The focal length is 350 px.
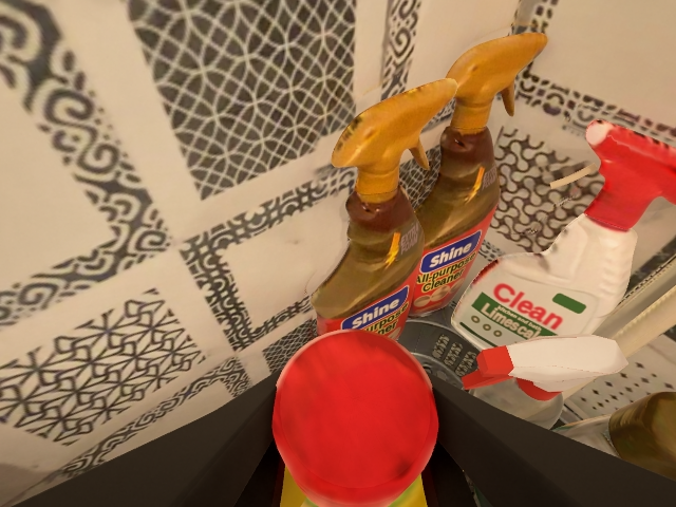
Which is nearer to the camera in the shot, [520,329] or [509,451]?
[509,451]

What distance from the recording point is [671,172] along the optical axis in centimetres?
20.5

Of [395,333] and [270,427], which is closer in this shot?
[270,427]

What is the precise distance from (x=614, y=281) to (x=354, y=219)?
7.73 inches

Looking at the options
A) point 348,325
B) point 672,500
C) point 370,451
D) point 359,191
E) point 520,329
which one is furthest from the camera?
point 520,329

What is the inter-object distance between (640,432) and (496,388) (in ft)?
0.319

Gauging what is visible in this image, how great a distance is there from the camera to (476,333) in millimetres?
349

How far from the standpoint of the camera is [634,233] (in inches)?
9.44

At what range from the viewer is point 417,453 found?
0.206 ft

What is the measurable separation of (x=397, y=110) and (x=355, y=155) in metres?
0.032

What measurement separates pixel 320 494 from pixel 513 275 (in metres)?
0.276

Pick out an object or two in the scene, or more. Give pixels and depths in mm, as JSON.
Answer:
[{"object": "white spray bottle", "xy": [573, 288], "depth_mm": 268}, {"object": "brown spray bottle", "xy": [397, 233], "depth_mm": 235}]

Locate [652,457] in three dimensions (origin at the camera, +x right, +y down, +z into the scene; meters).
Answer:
(0.161, 0.104, 0.181)

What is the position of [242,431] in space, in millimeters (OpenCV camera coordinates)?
(-14, 25, 51)

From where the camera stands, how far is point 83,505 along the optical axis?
0.104 feet

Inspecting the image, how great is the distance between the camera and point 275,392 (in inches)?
2.77

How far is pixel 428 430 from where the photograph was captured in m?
0.065

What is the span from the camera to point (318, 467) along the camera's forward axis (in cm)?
6.1
